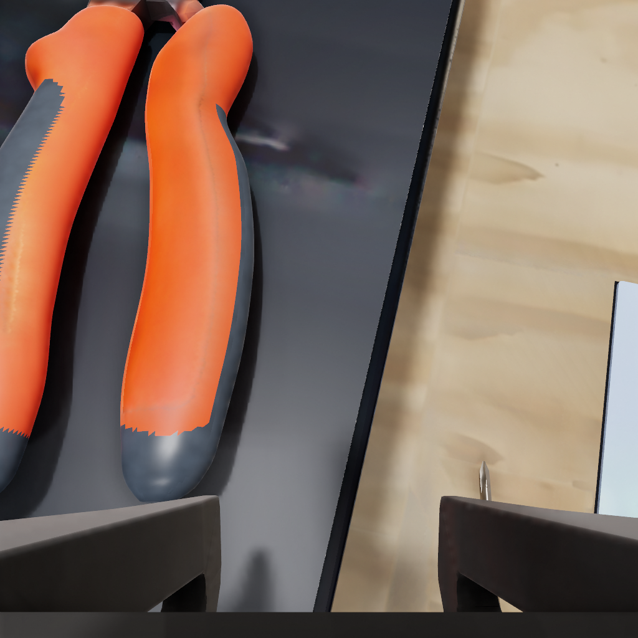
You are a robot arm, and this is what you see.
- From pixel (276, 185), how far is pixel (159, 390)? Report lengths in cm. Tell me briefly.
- From pixel (276, 185) to pixel (159, 390) it is 7.5 centimetres.
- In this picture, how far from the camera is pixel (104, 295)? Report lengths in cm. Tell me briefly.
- The z-distance from the camera to pixel (104, 295) is 18.1 centimetres.
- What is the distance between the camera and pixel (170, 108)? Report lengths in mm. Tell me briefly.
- Pixel (170, 108) lies at roughly 179 millimetres from the camera.
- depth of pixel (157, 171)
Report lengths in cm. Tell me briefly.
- The camera sees pixel (157, 171) at a depth of 17.3 centimetres.
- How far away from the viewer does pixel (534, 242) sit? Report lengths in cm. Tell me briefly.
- The depth of pixel (534, 242) is 39.0 centimetres.
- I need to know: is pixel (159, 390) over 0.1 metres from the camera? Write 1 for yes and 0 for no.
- 1
